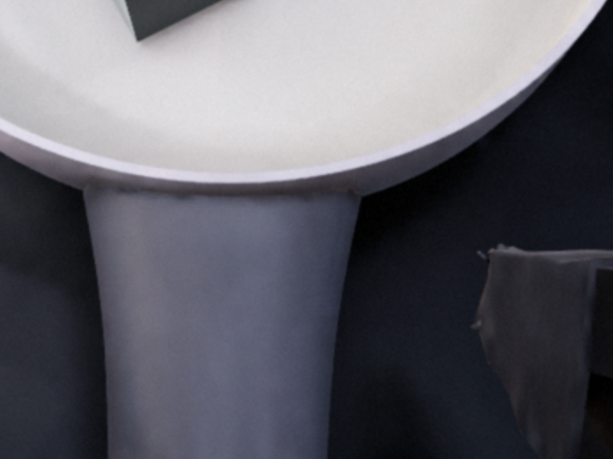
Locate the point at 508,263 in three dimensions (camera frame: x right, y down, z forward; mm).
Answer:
(21, 3, 109)

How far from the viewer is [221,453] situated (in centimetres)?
11.0

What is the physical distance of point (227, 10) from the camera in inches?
6.25

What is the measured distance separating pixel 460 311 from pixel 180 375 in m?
0.052

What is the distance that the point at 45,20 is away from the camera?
15.6 cm

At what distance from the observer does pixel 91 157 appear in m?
0.121

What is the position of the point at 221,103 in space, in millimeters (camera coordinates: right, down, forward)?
(-13, -19, 154)

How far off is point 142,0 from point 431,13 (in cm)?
4.6

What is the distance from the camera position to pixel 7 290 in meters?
0.147

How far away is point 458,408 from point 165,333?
50mm

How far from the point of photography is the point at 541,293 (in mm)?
102

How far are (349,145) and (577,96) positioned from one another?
1.54 inches

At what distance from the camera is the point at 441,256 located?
153mm

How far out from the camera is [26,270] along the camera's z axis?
148 mm

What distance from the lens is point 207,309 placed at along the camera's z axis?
118 mm

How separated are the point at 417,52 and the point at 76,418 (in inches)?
2.95

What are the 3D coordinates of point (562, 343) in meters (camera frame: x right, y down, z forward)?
(0.024, 0.011, 0.099)
